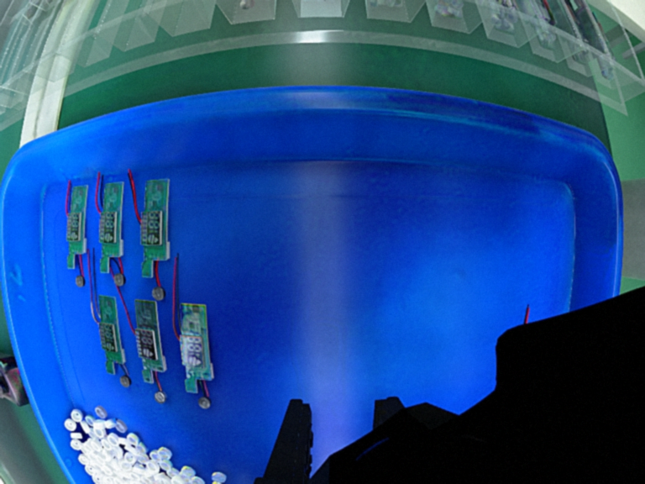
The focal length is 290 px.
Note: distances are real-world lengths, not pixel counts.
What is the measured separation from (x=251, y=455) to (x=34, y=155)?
185 mm

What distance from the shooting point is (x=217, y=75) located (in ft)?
0.357

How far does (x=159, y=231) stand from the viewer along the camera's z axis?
0.345 feet

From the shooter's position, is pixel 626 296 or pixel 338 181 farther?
pixel 338 181

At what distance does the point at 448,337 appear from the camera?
0.366ft

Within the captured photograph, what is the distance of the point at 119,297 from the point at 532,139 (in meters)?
0.195

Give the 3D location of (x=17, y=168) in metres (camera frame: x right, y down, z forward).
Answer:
(-0.160, -0.039, 0.084)

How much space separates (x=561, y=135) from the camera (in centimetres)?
8.5

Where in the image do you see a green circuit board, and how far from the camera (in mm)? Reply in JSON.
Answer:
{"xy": [114, 342], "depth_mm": 107}

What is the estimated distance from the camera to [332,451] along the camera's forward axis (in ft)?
0.374

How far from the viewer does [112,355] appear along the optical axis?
0.108m

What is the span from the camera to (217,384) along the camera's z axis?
11.2 centimetres

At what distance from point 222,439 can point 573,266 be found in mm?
203

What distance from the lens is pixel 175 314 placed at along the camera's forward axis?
0.361 feet

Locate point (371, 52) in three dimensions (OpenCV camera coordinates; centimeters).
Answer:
(2.2, -8.6, 10.8)

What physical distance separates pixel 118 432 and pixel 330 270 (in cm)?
16.2

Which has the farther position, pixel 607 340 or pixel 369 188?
pixel 369 188
